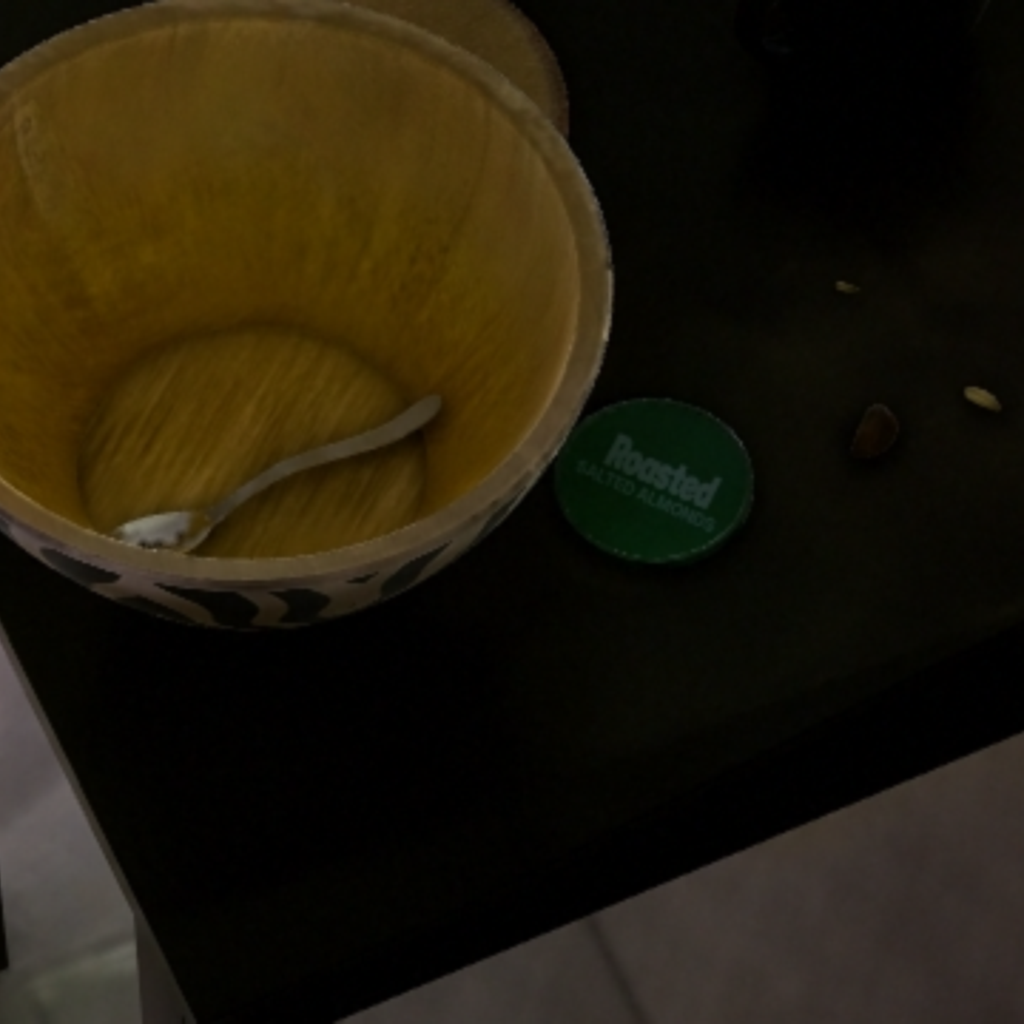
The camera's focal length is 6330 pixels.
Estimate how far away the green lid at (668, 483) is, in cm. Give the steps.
Physical size ~ 8.9 cm
Opposite edges: (551, 483), (753, 483)
Size in pixels = 753 - 551 = 202 px
Depth = focal length * physical size / size in pixels = 6330 * 8.9 / 202 = 278.9 cm
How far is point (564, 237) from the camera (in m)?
2.693
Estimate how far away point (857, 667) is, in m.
2.735
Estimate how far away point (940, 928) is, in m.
3.520
